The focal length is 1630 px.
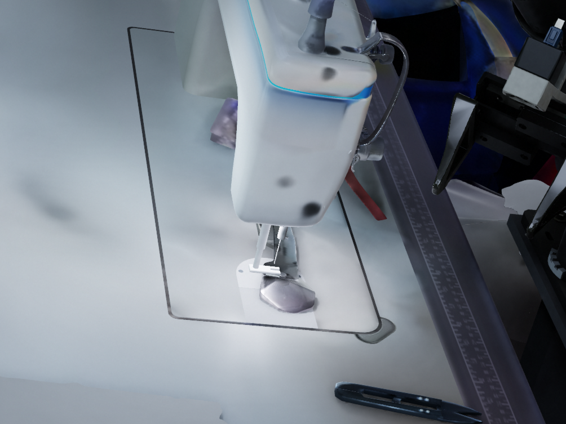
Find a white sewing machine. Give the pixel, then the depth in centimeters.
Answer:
[189,81], 162.6 centimeters

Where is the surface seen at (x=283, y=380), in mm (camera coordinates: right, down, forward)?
(0, 130, 1259)

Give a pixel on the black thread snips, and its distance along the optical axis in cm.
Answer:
(353, 397), 125.1 cm

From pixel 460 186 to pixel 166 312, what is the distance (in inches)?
35.32

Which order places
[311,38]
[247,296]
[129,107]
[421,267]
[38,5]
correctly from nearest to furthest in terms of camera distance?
1. [311,38]
2. [247,296]
3. [421,267]
4. [129,107]
5. [38,5]

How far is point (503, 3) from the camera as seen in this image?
2.249 meters

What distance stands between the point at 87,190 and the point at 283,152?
0.238 m

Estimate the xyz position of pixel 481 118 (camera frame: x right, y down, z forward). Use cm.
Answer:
(15.9, -7.5, 131.4)

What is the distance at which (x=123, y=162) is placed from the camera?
58.56 inches

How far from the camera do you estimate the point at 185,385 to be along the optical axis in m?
1.227

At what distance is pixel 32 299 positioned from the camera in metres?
1.279

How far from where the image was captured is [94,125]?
1.533 metres

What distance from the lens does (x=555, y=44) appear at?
121.0 centimetres

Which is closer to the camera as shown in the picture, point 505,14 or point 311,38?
point 311,38

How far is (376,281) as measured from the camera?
4.617 ft

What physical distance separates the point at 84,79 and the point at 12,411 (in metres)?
0.533

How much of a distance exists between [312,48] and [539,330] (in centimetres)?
41.3

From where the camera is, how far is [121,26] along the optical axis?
172.5cm

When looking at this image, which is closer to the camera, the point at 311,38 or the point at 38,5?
the point at 311,38
